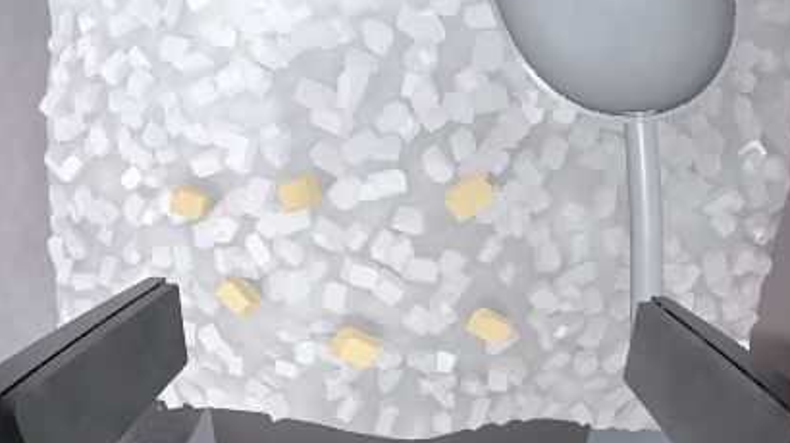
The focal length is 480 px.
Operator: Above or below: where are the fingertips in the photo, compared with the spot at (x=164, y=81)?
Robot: Below.
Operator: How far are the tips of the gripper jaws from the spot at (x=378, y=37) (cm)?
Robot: 11.8 cm.
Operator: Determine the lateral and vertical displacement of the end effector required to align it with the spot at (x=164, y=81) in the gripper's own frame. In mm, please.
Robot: Left: 97 mm, up: 64 mm.
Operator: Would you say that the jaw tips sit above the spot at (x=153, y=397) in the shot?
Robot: Yes.
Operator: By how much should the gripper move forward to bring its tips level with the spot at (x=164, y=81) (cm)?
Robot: 9.4 cm.
